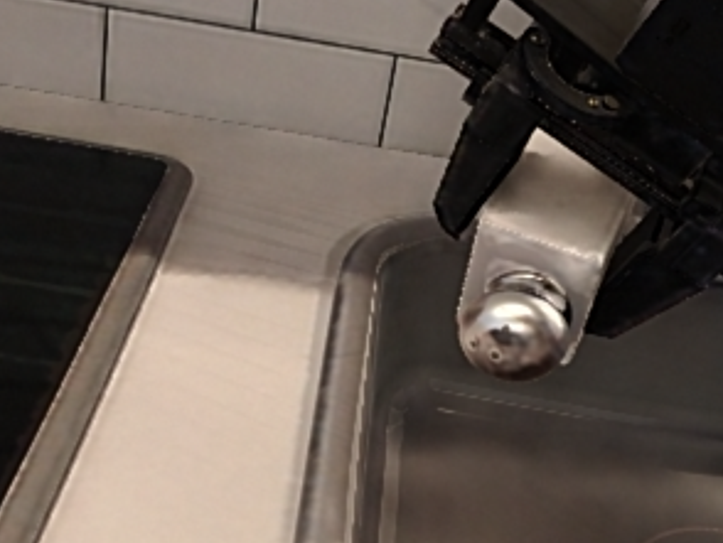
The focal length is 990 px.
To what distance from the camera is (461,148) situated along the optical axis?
0.23 meters

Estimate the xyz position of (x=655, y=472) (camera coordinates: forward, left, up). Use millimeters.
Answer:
(349, -104, -71)

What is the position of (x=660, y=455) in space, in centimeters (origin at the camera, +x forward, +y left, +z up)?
(35.5, -10.8, -6.6)

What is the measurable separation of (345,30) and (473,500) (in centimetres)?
17.2

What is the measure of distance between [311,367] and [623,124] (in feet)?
0.36

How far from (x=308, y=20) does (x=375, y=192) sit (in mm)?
68

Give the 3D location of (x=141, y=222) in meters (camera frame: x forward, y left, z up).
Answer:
(0.311, 0.067, 0.016)

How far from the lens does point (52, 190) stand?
319 millimetres

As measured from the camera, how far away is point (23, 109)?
369mm

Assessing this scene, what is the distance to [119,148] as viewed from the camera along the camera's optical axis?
1.136 feet

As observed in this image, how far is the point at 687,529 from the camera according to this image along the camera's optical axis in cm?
32.8

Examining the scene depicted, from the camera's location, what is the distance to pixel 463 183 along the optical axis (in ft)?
0.78

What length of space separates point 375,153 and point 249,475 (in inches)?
6.85

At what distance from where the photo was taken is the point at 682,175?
0.707 feet

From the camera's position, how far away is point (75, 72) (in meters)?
0.38

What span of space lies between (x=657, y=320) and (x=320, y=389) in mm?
138

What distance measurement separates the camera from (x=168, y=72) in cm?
37.5
